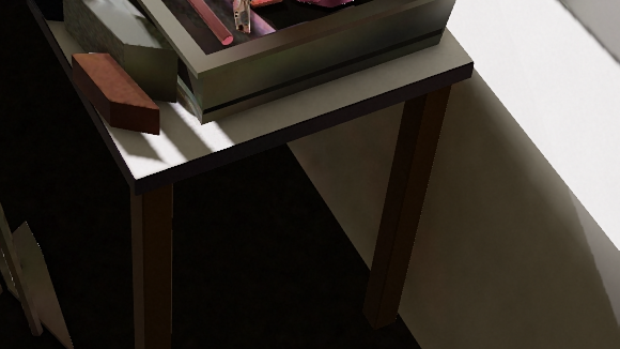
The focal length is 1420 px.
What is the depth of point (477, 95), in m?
2.183
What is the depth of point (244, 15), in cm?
200.1
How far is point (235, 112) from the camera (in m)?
2.074
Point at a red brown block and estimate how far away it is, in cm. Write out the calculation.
Position in the image: (126, 101)
Edges: (76, 53), (151, 134)
Apparent span = √((151 - 76)² + (134 - 53)²) = 110 px
True span ≈ 16.3 cm
Distance = focal length · true span / apparent span = 1420 · 16.3 / 110 = 210.4 cm
